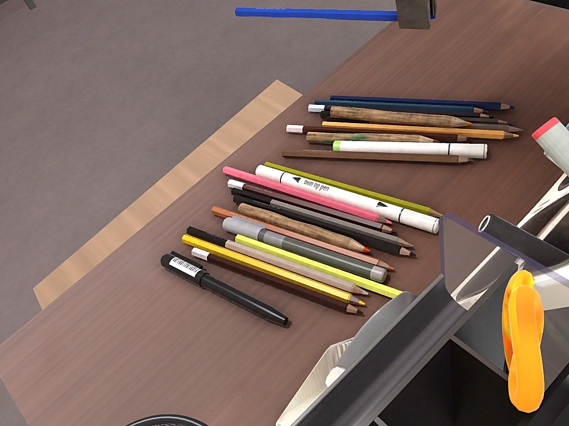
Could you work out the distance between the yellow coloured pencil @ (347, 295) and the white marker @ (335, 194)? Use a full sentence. The vector from the yellow coloured pencil @ (347, 295) to the white marker @ (335, 194) has a length of 0.093 metres.
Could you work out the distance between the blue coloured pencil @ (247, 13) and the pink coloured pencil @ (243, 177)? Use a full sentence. The vector from the blue coloured pencil @ (247, 13) to the pink coloured pencil @ (243, 177) has a length of 0.137 metres.
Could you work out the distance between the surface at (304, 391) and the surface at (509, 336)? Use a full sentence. The vector from the surface at (304, 391) to the surface at (509, 336) has a length of 0.148 metres.
